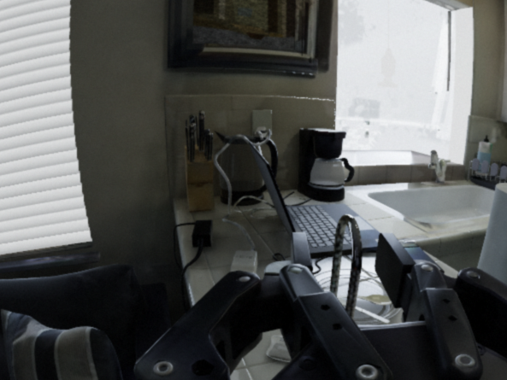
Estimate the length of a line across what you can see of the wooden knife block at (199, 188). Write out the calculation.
Actual span ≈ 19.6 cm
Edges: (198, 150), (201, 211)
Apparent span = √((201 − 198)² + (211 − 150)²) = 61 px
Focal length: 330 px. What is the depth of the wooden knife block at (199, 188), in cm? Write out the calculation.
Distance from the camera = focal length × actual span / apparent span = 330 × 19.6 / 61 = 106.0 cm
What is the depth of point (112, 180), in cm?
109.2
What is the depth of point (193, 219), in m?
0.99
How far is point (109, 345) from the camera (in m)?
0.61
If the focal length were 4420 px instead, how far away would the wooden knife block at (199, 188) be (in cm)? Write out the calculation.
Distance from the camera = focal length × actual span / apparent span = 4420 × 19.6 / 61 = 1420.2 cm
